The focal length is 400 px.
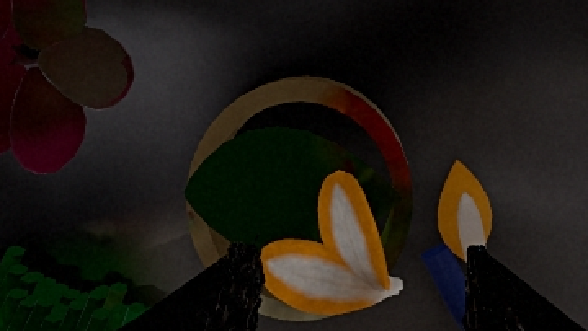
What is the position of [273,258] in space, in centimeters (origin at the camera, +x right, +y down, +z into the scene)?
(-0.4, 3.1, 14.9)

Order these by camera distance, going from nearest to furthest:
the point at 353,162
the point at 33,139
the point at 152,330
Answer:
the point at 152,330 → the point at 33,139 → the point at 353,162

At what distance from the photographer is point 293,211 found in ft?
0.482

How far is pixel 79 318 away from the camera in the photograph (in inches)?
7.11

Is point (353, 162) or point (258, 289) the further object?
point (353, 162)

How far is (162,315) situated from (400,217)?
0.309ft

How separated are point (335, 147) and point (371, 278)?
4.4cm

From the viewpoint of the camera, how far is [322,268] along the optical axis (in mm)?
141

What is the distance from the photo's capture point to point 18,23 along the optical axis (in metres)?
0.084

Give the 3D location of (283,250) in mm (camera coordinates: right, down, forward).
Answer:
(-1, 28, 148)

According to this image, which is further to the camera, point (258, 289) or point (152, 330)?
point (258, 289)

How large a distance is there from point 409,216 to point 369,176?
0.021m

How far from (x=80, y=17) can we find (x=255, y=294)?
67 mm

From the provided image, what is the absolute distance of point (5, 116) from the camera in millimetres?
91

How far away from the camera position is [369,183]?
13.9 cm

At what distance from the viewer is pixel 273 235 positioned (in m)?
0.152

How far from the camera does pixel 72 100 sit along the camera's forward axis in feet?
0.286
